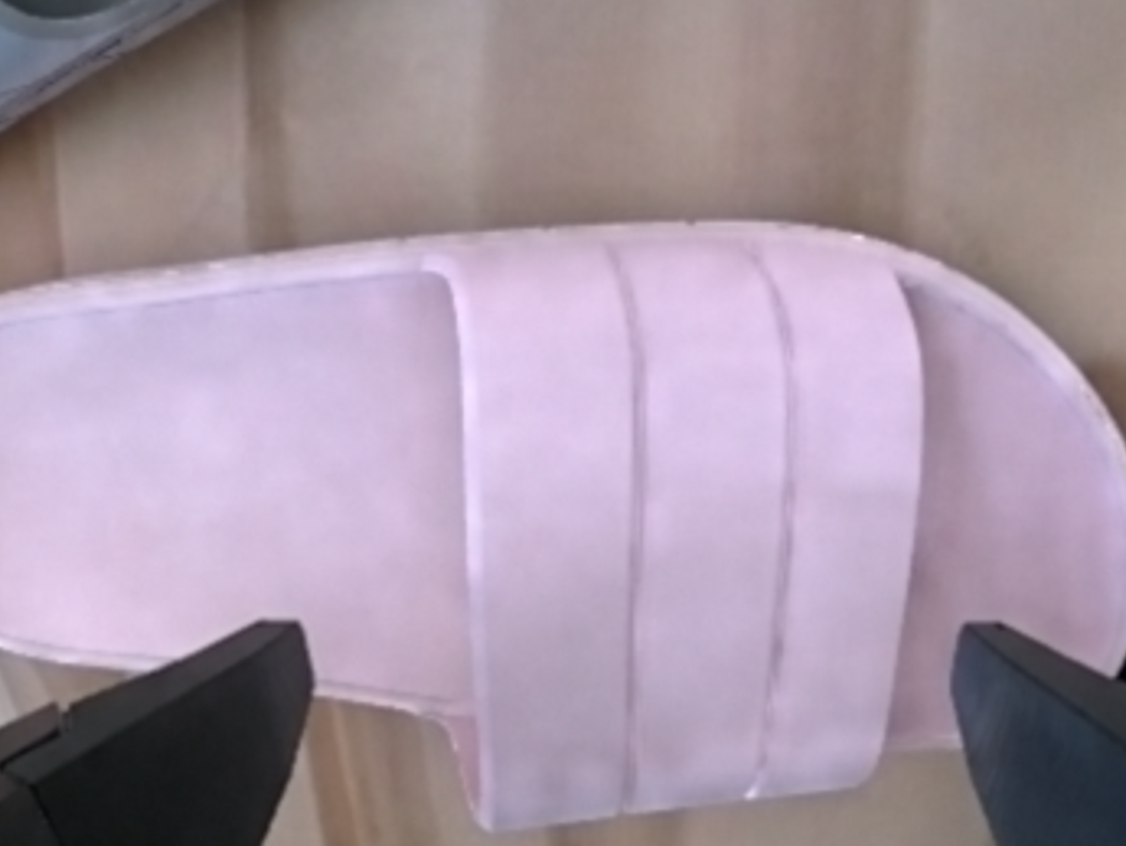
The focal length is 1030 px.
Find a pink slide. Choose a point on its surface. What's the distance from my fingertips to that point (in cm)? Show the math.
Where the fingertips would meet: at (626, 638), depth ≈ 12.2 cm
Pink slide: at (409, 491), depth ≈ 17.8 cm
Ahead = object depth − fingertip depth = 17.8 − 12.2 = 5.6 cm
Right of the fingertips ≈ -3.9 cm
Down from the fingertips ≈ -2.0 cm
Total distance = √(ahead² + right² + down²) = √(5.6² + (-3.9)² + (-2.0)²) = 7.1 cm
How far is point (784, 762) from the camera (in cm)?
16.7
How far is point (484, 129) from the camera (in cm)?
17.4
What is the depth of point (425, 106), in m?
0.172
